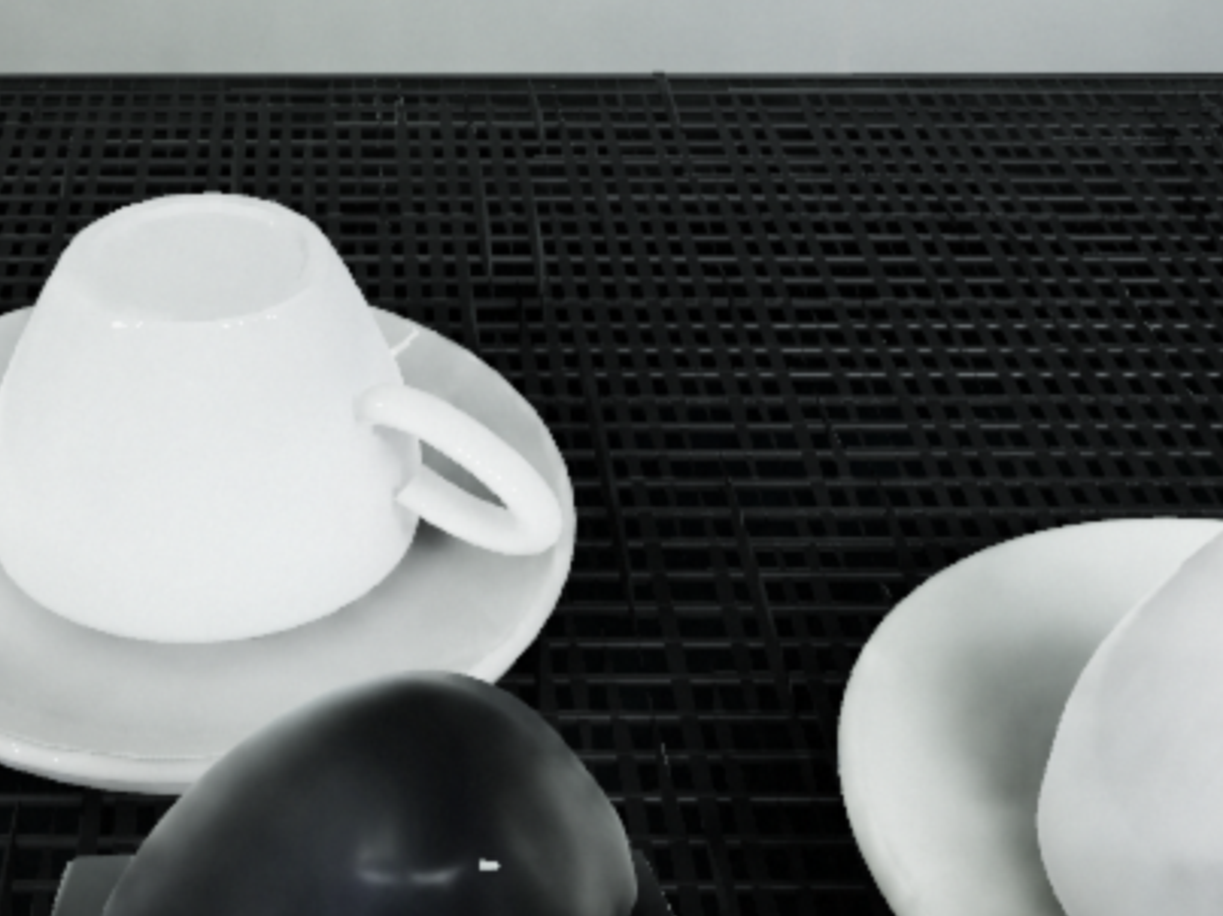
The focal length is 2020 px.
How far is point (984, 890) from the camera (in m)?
0.259
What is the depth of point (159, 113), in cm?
45.9
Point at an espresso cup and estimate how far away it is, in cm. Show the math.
Location: (192, 441)
Opposite edges: (175, 197), (305, 621)
Apparent span = √((305 - 175)² + (621 - 197)²) = 443 px
Physical span ≈ 6.8 cm
Depth = focal length · physical span / apparent span = 2020 · 6.8 / 443 = 31.0 cm
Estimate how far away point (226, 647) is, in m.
0.303
